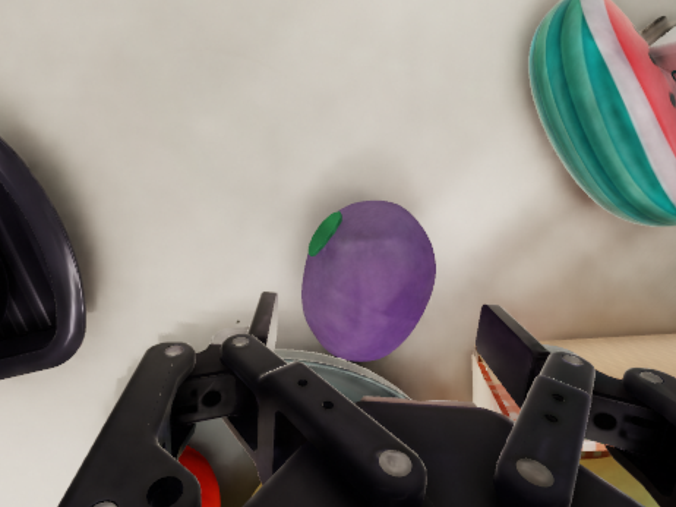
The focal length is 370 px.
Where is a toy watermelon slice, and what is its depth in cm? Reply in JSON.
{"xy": [625, 117], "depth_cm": 15.9}
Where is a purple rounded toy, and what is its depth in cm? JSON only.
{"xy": [378, 265], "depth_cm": 16.6}
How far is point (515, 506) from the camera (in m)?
0.065
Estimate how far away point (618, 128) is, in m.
0.162
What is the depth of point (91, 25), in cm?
20.3
